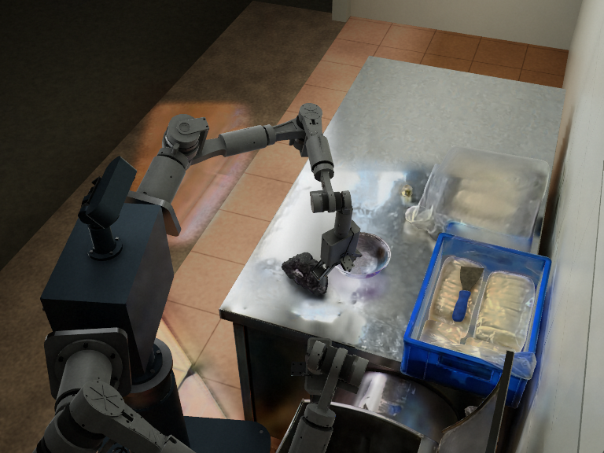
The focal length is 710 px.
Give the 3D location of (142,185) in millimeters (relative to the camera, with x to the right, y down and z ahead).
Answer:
(-358, -93, 1587)

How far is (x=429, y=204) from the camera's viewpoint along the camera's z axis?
7.366ft

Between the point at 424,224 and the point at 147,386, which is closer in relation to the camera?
the point at 147,386

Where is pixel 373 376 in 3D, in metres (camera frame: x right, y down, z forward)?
(0.189, 0.398, 1.875)

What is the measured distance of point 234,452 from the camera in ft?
7.125

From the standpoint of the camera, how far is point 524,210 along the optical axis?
2.191 metres

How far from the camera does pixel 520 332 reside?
177.0 cm

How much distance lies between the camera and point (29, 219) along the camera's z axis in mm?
3355

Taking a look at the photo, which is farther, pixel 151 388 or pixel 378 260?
pixel 378 260

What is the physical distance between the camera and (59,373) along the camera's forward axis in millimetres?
1270

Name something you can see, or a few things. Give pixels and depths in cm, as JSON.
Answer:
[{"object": "steel machine", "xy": [470, 432], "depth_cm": 155.5}, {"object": "blue plastic crate", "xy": [482, 380], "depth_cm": 171.3}, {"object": "blue handled scraper", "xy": [472, 275], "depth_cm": 191.0}]

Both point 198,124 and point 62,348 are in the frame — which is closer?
point 62,348

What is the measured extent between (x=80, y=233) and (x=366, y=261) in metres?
0.939

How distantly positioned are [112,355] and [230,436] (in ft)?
3.424

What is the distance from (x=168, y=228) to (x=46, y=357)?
1.465 feet

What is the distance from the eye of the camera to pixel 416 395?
5.998ft

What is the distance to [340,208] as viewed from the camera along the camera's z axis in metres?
1.668

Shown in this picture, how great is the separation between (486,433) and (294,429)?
19.44 inches
